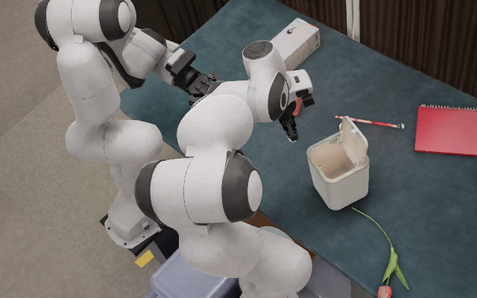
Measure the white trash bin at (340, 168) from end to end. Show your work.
Real size ≈ 20.7 cm
Endpoints: (324, 138), (363, 197)
Size in pixels = √((363 - 324)² + (197 - 138)²) = 71 px
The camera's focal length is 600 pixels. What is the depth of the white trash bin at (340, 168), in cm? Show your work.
Depth = focal length × real size / size in pixels = 600 × 20.7 / 71 = 174.9 cm
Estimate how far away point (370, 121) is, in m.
1.835
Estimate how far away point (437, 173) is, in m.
1.696
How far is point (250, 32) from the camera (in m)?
2.165
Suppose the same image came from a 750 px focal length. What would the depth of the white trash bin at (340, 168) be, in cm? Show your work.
Depth = focal length × real size / size in pixels = 750 × 20.7 / 71 = 218.7 cm
